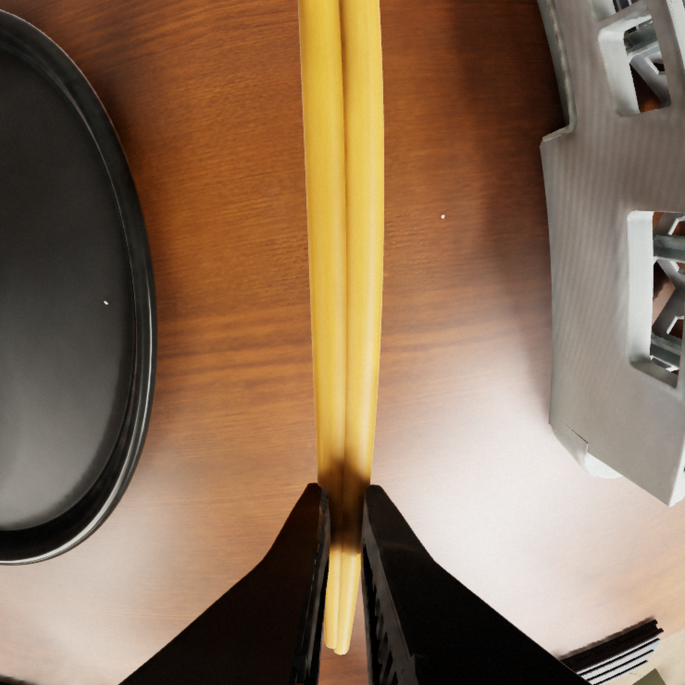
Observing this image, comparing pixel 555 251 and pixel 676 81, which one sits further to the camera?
pixel 555 251

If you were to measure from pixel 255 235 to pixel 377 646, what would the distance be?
0.559ft

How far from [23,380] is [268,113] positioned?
0.19 meters

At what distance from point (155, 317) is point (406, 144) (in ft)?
0.45

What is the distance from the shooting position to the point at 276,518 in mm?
239

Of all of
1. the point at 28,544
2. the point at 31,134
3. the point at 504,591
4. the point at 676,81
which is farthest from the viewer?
the point at 504,591

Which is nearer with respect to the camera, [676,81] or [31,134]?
[676,81]

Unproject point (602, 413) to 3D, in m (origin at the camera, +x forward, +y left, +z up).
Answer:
(0.181, -0.118, -0.032)

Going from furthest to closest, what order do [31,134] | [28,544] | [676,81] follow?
[28,544] > [31,134] > [676,81]

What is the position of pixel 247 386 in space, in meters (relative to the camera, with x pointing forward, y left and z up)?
(0.217, 0.046, -0.022)

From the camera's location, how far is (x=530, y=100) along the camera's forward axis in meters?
0.19

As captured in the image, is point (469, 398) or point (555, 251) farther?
point (469, 398)

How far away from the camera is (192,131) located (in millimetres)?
182

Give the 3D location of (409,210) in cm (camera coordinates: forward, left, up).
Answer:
(20.0, -3.1, 6.0)

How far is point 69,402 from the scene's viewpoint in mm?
207

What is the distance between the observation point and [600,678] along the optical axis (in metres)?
0.30

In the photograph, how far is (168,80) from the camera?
0.17m

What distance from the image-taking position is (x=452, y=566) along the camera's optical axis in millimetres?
259

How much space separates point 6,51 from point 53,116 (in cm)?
5.7

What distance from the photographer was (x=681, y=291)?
20.7 centimetres

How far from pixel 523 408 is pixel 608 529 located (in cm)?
13.9

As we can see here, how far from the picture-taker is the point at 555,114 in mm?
191

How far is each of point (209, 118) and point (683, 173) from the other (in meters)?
0.19
